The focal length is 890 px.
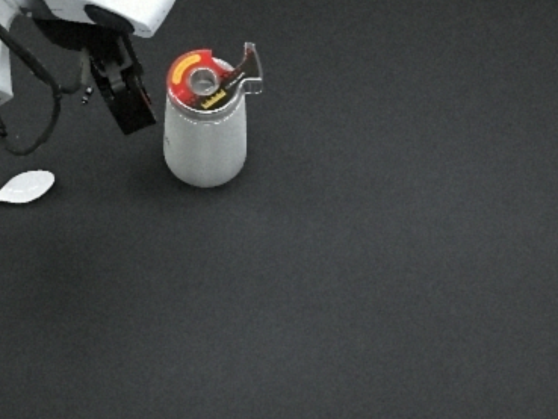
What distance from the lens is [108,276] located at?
880 mm

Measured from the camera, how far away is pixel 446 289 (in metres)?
0.90

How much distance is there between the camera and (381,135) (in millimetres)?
962

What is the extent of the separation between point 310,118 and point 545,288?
0.30 m

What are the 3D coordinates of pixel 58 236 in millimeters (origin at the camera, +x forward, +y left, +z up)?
(891, 216, -27)

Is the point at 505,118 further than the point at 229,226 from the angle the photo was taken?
Yes

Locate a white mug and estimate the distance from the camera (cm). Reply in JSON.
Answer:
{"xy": [192, 152], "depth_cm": 85.7}

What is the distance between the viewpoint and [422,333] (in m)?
0.88

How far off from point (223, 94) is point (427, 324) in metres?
0.31

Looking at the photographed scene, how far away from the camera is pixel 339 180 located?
93.8cm

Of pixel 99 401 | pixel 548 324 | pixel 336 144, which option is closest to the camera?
pixel 99 401

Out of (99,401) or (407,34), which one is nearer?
(99,401)

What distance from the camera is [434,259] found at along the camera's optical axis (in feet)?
2.99

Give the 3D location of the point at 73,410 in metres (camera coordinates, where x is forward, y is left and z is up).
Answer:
(0.829, 0.188, -0.185)

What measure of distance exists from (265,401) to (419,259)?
0.706 feet

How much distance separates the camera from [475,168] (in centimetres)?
95.6

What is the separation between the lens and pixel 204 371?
852mm

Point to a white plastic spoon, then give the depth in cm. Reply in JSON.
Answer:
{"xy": [41, 180], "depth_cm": 90.6}

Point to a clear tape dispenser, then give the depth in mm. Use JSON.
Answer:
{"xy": [233, 83], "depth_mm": 807}

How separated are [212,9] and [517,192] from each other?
0.39 m
